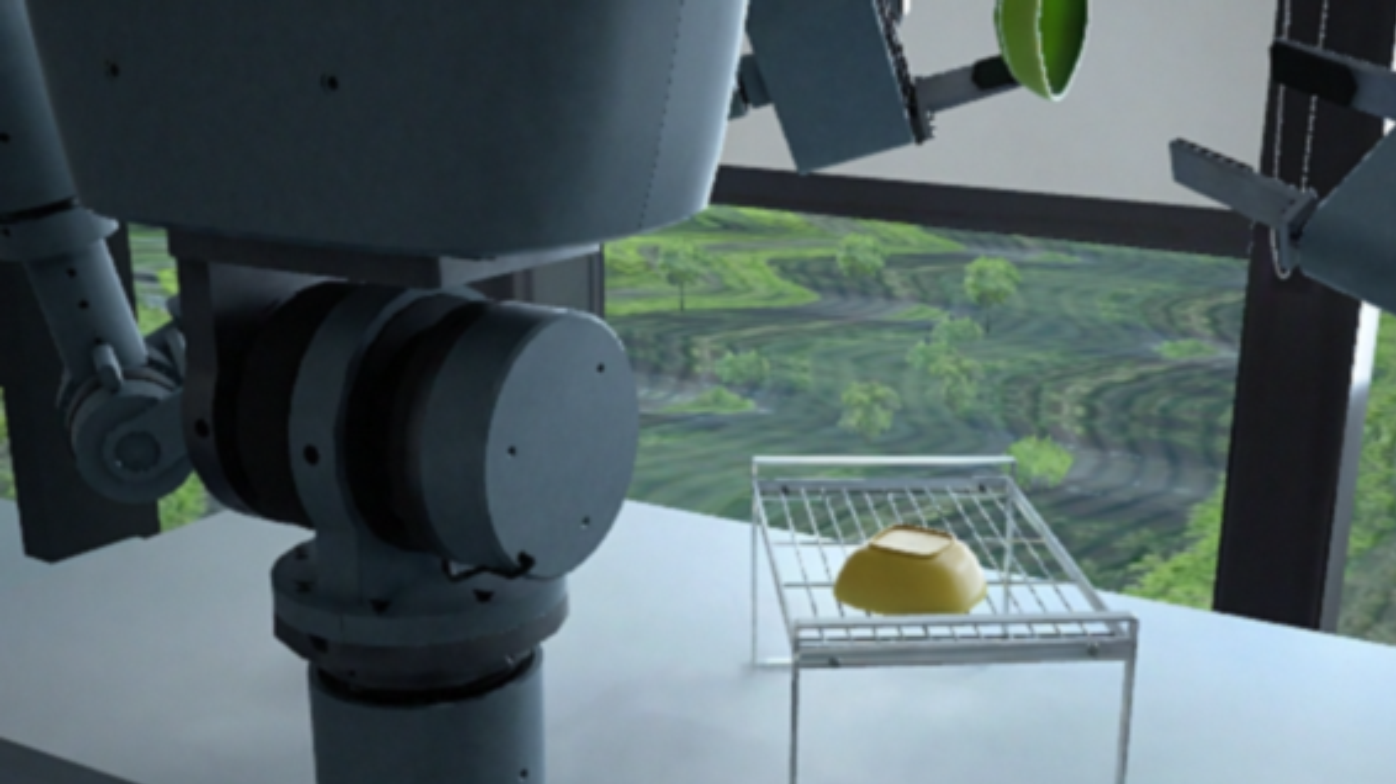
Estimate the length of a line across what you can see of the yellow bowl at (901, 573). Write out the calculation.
Real span ≈ 9.1 cm
Opposite edges: (841, 570), (981, 570)
Apparent span = 981 - 841 = 140 px
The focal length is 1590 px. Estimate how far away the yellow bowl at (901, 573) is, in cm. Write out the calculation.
Depth = focal length × real span / apparent span = 1590 × 9.1 / 140 = 103.3 cm
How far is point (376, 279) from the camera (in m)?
0.578
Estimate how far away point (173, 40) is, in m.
0.545
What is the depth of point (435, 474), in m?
0.591
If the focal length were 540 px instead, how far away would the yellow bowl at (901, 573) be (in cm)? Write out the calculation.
Depth = focal length × real span / apparent span = 540 × 9.1 / 140 = 35.1 cm
